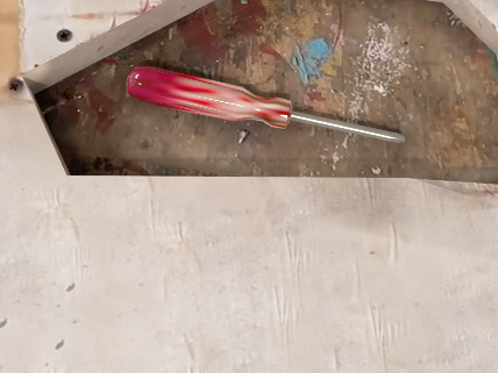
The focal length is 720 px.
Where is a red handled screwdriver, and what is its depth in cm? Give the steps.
Position in the image: (277, 113)
Opposite edges: (126, 80), (404, 138)
Apparent size = √((404 − 126)² + (138 − 80)²) = 284 px
Actual size ≈ 16.9 cm
Depth = focal length × actual size / apparent size = 720 × 16.9 / 284 = 42.8 cm
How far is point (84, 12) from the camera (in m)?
0.414
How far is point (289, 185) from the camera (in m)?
0.399
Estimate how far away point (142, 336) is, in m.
0.359
